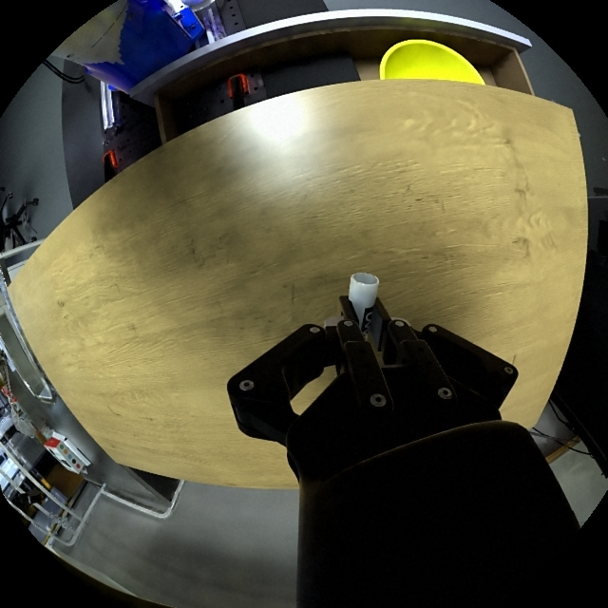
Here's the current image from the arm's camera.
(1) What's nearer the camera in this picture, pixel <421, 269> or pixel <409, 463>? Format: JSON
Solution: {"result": "pixel <409, 463>"}
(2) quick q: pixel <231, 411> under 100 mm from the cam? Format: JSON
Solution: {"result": false}
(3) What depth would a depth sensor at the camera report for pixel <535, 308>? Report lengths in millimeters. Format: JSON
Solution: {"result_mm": 241}
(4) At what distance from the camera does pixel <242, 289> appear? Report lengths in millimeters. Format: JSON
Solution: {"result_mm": 259}
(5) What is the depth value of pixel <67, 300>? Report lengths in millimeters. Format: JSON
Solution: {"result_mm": 287}
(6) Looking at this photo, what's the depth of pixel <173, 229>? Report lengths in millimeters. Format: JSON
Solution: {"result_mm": 236}
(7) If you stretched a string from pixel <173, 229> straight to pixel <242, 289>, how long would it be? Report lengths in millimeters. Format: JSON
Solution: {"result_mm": 105}
